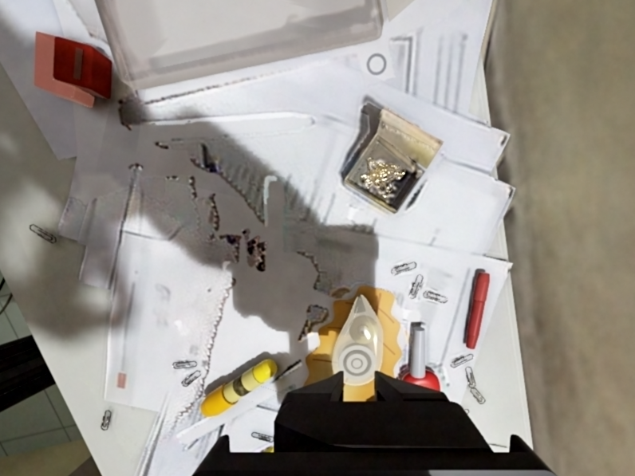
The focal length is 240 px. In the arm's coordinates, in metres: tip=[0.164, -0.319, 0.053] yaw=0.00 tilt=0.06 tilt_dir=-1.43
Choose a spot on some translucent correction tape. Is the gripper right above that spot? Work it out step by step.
Translucent correction tape: pixel (366, 356)
Spot straight below the gripper: (356, 353)
Gap right in the image ≈ 0.009 m
Gap up in the image ≈ -0.003 m
Image right, in the arm's axes = (cos(yaw), sin(yaw)) = (cos(0.00), sin(0.00)) = (1.000, 0.000)
Image up, in the arm's axes = (-sin(yaw), cos(yaw)) = (0.000, 1.000)
Move = gap right × image right + gap up × image up = 0.009 × (1.000, 0.000) + (-0.003) × (0.000, 1.000) = (0.009, -0.003) m
Target = tip + move = (0.164, -0.319) + (0.009, -0.003) = (0.173, -0.322) m
Length of the move = √(0.009² + (-0.003)²) = 0.009 m
Lined up (within 0.02 m)? 0.009 < 0.02, so yes
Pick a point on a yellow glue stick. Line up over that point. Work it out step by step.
Yellow glue stick: pixel (260, 374)
Spot straight below the gripper: (356, 353)
Gap right in the image ≈ -0.082 m
Gap up in the image ≈ -0.018 m
Image right, in the arm's axes = (cos(yaw), sin(yaw)) = (cos(0.00), sin(0.00)) = (1.000, 0.000)
Image up, in the arm's axes = (-sin(yaw), cos(yaw)) = (0.000, 1.000)
Move = gap right × image right + gap up × image up = -0.082 × (1.000, 0.000) + (-0.018) × (0.000, 1.000) = (-0.082, -0.018) m
Target = tip + move = (0.164, -0.319) + (-0.082, -0.018) = (0.082, -0.337) m
Length of the move = √((-0.082)² + (-0.018)²) = 0.084 m
Lined up already (within 0.02 m)? 0.084 ≥ 0.02, so no
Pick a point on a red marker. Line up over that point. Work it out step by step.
Red marker: pixel (475, 324)
Spot straight below the gripper: (356, 353)
Gap right in the image ≈ 0.103 m
Gap up in the image ≈ 0.024 m
Image right, in the arm's axes = (cos(yaw), sin(yaw)) = (cos(0.00), sin(0.00)) = (1.000, 0.000)
Image up, in the arm's axes = (-sin(yaw), cos(yaw)) = (0.000, 1.000)
Move = gap right × image right + gap up × image up = 0.103 × (1.000, 0.000) + 0.024 × (0.000, 1.000) = (0.103, 0.024) m
Target = tip + move = (0.164, -0.319) + (0.103, 0.024) = (0.267, -0.295) m
Length of the move = √(0.103² + 0.024²) = 0.106 m
Lined up already (within 0.02 m)? 0.106 ≥ 0.02, so no
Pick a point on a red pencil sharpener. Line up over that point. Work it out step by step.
Red pencil sharpener: pixel (65, 58)
Spot straight below the gripper: (356, 353)
Gap right in the image ≈ -0.204 m
Gap up in the image ≈ 0.221 m
Image right, in the arm's axes = (cos(yaw), sin(yaw)) = (cos(0.00), sin(0.00)) = (1.000, 0.000)
Image up, in the arm's axes = (-sin(yaw), cos(yaw)) = (0.000, 1.000)
Move = gap right × image right + gap up × image up = -0.204 × (1.000, 0.000) + 0.221 × (0.000, 1.000) = (-0.204, 0.221) m
Target = tip + move = (0.164, -0.319) + (-0.204, 0.221) = (-0.040, -0.098) m
Length of the move = √((-0.204)² + 0.221²) = 0.301 m
Lined up already (within 0.02 m)? 0.301 ≥ 0.02, so no
